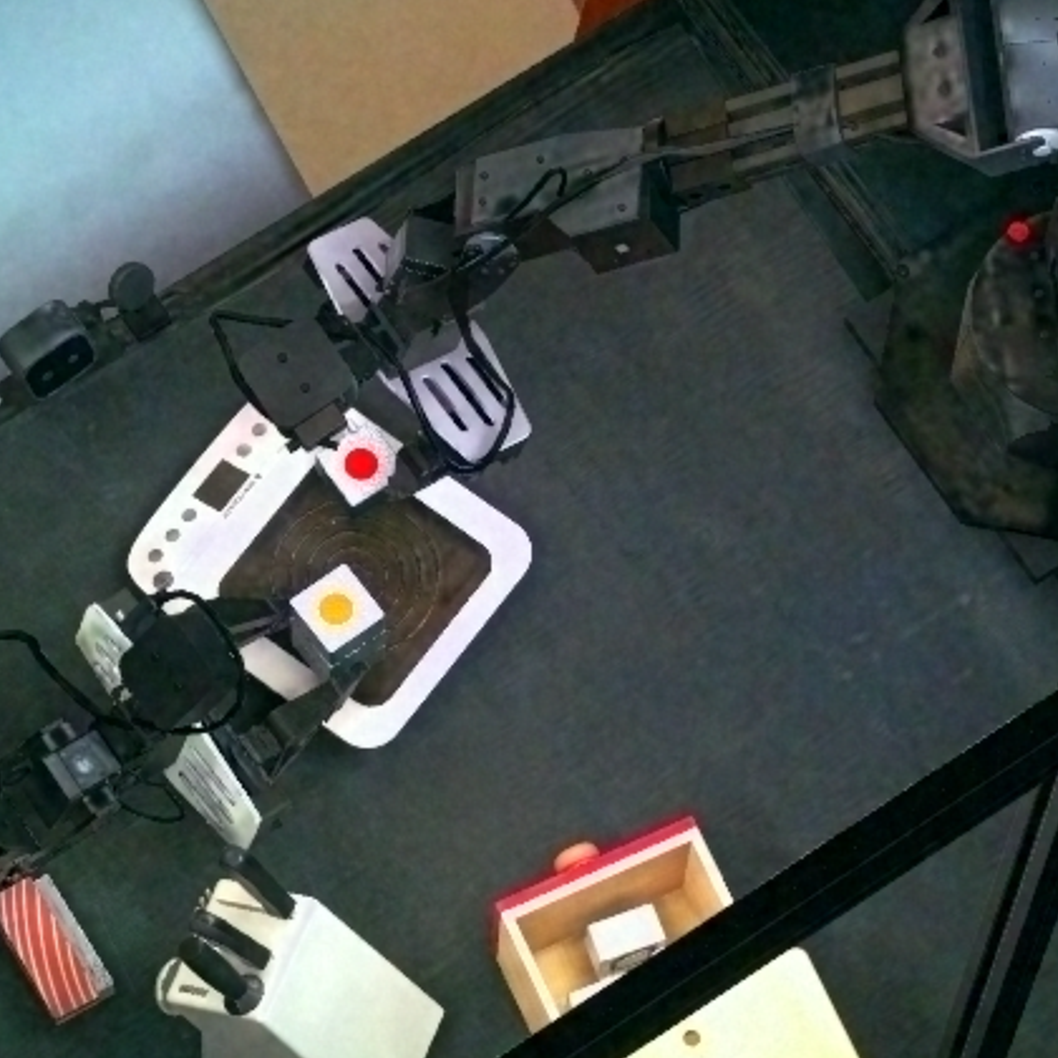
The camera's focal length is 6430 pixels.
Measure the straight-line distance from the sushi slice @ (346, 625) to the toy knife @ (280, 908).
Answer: Looks like 0.6 feet.
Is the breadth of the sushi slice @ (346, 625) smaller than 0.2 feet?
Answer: Yep.
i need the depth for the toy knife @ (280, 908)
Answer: Close to 10.8 feet.
